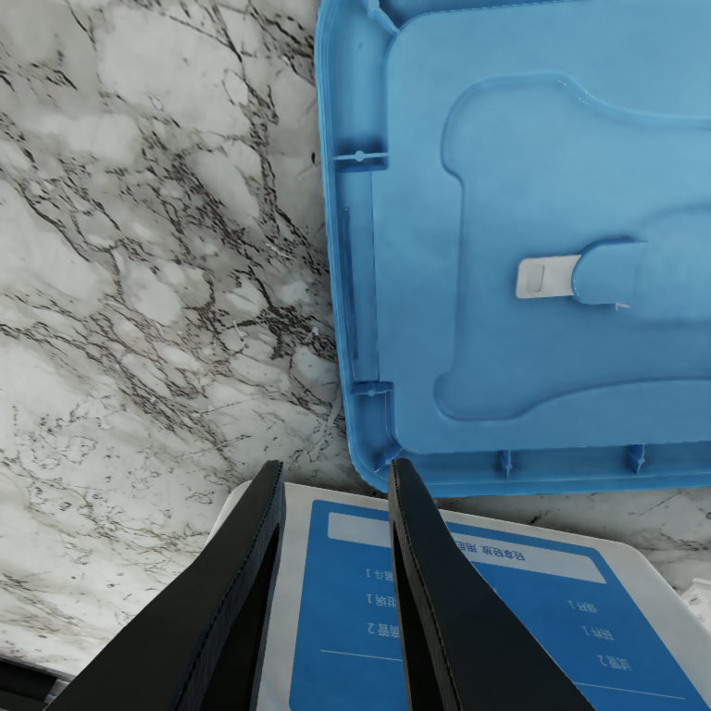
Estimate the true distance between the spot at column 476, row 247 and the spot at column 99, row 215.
The distance is about 170 mm.
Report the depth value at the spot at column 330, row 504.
It's roughly 222 mm from the lens.
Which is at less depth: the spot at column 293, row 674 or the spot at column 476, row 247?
The spot at column 293, row 674 is the nearer one.
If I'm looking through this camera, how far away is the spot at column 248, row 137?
I'd say 160 mm.
